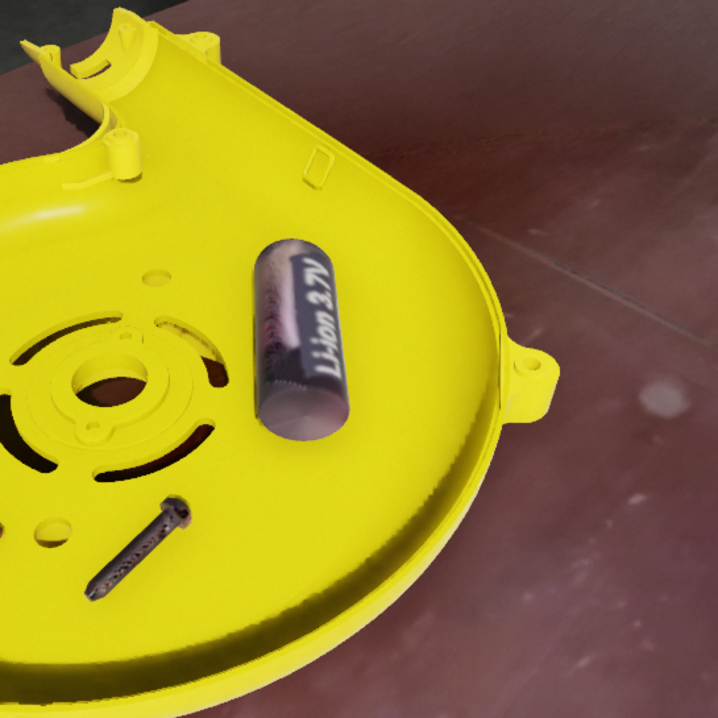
Compute the depth of the dark battery near (312,352) in camera coordinates. In inches, please. Roughly is fine. Leave out the unit.
7
